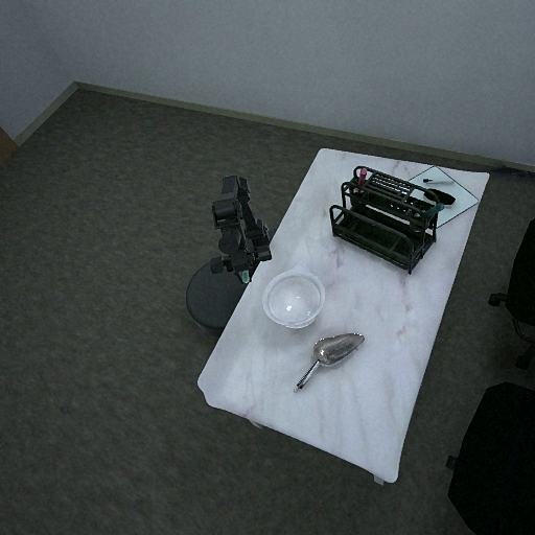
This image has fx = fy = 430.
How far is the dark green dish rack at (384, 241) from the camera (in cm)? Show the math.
Real span ≈ 39.4 cm
Edge pixels: (341, 193), (436, 240)
Span in pixels = sqrt((436 - 341)^2 + (240 - 193)^2) = 106 px
Depth = focal length * real span / span in pixels = 430 * 39.4 / 106 = 159.8 cm
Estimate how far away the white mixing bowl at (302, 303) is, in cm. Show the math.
Real span ≈ 21.3 cm
Edge pixels: (272, 319), (315, 277)
Span in pixels = sqrt((315 - 272)^2 + (319 - 277)^2) = 60 px
Depth = focal length * real span / span in pixels = 430 * 21.3 / 60 = 152.7 cm
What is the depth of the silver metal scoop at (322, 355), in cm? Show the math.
Real span ≈ 9.4 cm
Edge pixels: (315, 344), (330, 366)
Span in pixels = sqrt((330 - 315)^2 + (366 - 344)^2) = 27 px
Depth = focal length * real span / span in pixels = 430 * 9.4 / 27 = 149.7 cm
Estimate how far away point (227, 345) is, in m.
1.593
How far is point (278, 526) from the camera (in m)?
1.867
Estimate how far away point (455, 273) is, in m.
1.551
